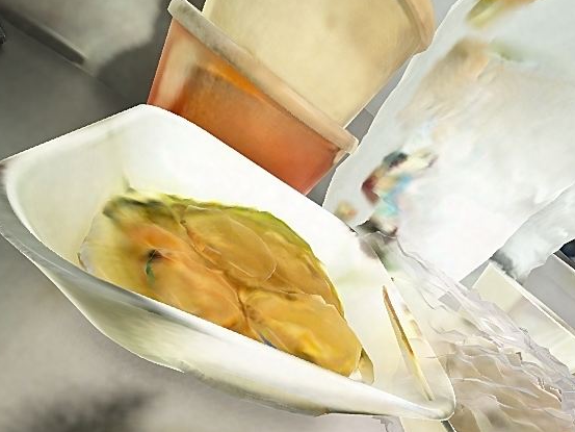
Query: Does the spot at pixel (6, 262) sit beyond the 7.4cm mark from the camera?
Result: yes
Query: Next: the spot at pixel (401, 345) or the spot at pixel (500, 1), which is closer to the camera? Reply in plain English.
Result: In this photo, of the spot at pixel (401, 345) and the spot at pixel (500, 1), the one closer to the camera is the spot at pixel (401, 345).
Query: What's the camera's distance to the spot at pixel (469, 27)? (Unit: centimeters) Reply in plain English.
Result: The depth of the spot at pixel (469, 27) is 22cm.
